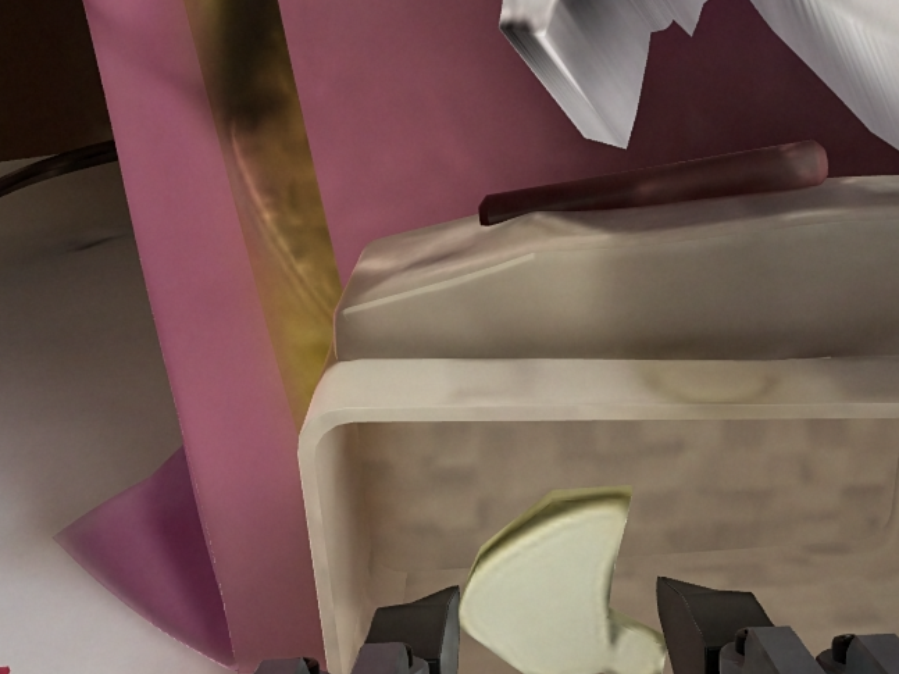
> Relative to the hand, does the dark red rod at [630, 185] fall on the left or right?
I'm going with right.
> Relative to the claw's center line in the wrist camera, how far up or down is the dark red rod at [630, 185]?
3.2 inches up relative to the gripper axis.
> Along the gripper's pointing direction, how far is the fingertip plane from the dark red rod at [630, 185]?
1.0 inches along the approach axis.
